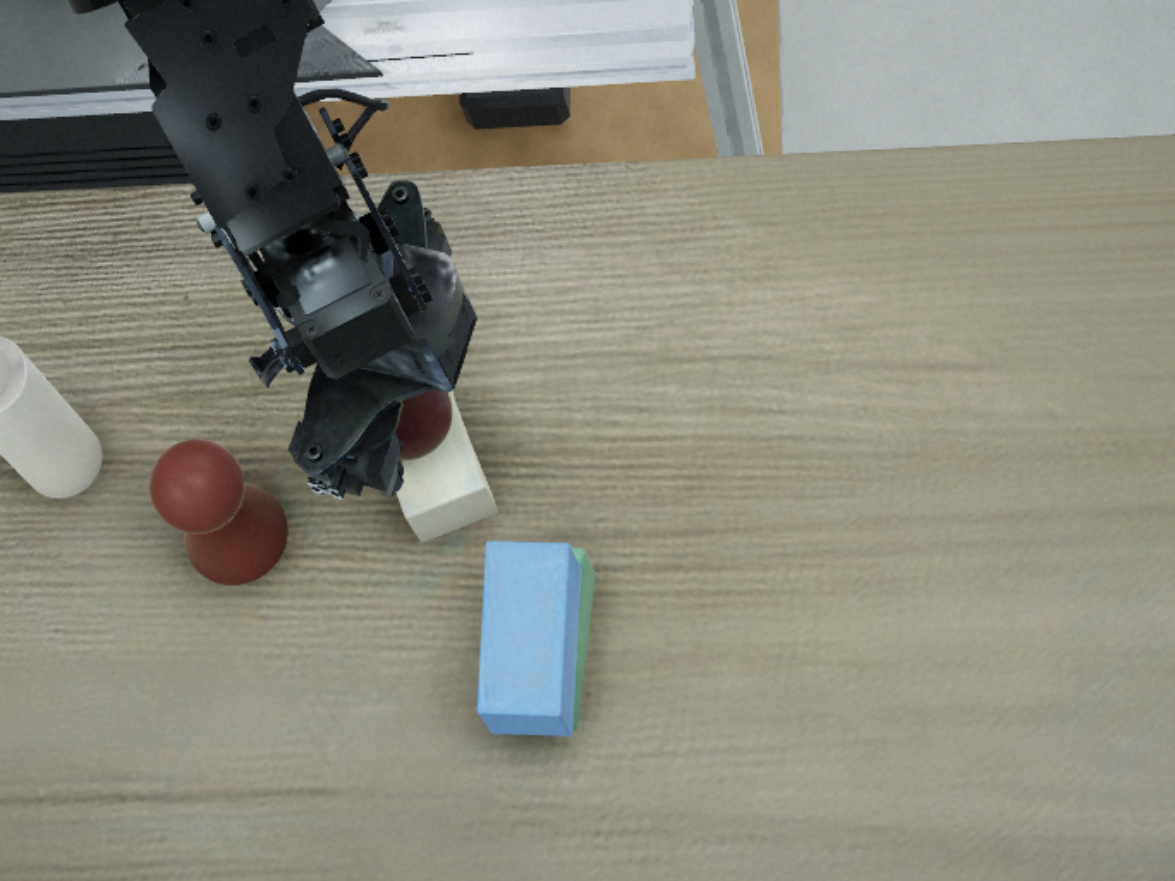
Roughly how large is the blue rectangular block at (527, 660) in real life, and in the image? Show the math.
Real size ≈ 6.3 cm
Opposite edges: (524, 734), (534, 542)
Size in the image = √((534 - 524)² + (734 - 542)²) = 192 px
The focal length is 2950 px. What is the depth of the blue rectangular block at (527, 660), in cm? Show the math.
Depth = focal length × real size / size in the image = 2950 × 6.3 / 192 = 96.8 cm
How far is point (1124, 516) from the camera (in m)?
1.00
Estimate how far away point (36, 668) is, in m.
1.04
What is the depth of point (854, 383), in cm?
103.5
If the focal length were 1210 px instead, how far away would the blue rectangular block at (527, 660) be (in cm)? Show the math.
Depth = focal length × real size / size in the image = 1210 × 6.3 / 192 = 39.7 cm
